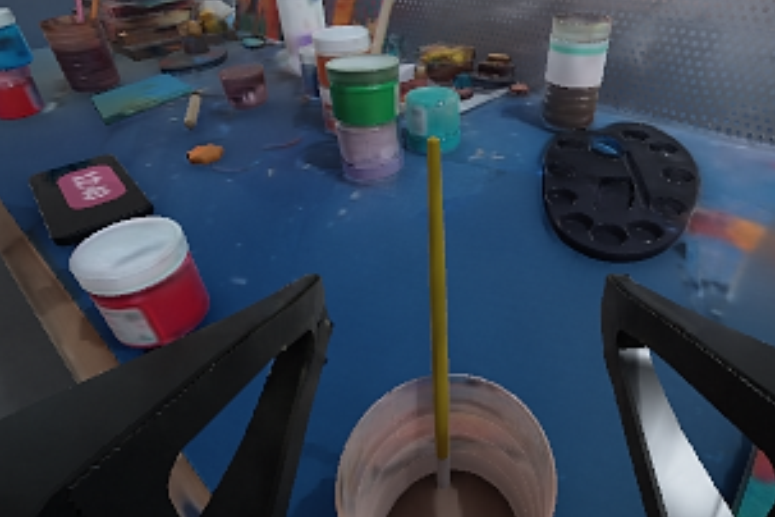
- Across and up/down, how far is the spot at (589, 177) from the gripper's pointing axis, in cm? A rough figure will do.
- 12 centimetres right and 10 centimetres down.
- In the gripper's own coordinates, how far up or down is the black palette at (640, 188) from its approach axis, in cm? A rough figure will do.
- 11 centimetres down.
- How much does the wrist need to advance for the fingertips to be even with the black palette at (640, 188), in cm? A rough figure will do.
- 29 centimetres.
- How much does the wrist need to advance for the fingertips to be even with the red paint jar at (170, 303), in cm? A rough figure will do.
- 12 centimetres.
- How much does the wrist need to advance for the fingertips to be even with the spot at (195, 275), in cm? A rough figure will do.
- 15 centimetres.
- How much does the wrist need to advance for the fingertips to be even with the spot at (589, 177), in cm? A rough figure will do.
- 31 centimetres.
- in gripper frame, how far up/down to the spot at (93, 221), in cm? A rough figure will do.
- 12 centimetres down.
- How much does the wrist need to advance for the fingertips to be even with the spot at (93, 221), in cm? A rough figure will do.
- 24 centimetres.
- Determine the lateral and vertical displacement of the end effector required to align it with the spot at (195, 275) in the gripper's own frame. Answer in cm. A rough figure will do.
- 17 centimetres left and 10 centimetres down.
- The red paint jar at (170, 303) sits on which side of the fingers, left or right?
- Left.
